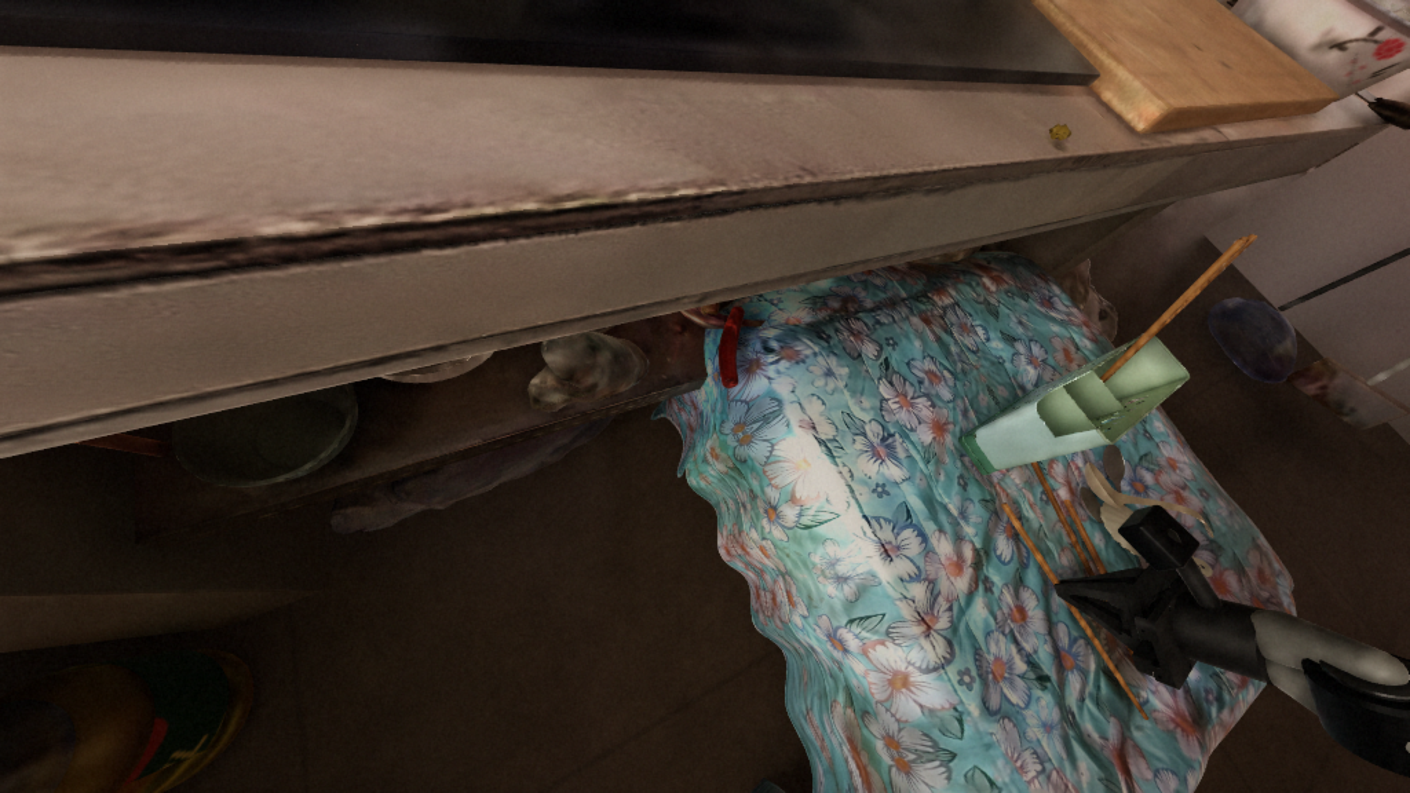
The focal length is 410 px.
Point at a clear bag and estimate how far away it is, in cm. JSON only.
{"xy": [605, 358], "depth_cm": 47.0}
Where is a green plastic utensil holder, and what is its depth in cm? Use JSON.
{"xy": [1067, 405], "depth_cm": 46.0}
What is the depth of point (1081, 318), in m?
0.694
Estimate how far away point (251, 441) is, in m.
0.440
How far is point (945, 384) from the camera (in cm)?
54.4
